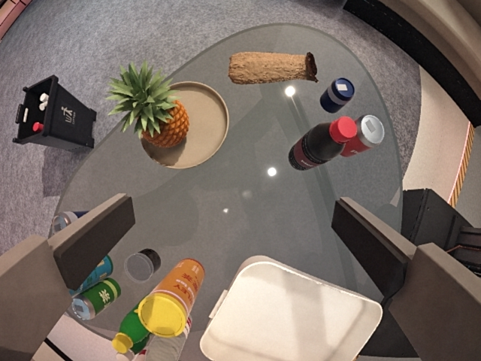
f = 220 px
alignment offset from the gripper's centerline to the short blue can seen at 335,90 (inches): right: 7.7 / up: 4.2
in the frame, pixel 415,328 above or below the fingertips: below
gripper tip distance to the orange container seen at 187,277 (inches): 11.8
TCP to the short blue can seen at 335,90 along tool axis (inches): 13.3
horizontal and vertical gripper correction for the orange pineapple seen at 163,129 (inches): left: 4.9 / up: 1.0
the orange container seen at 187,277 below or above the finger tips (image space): below
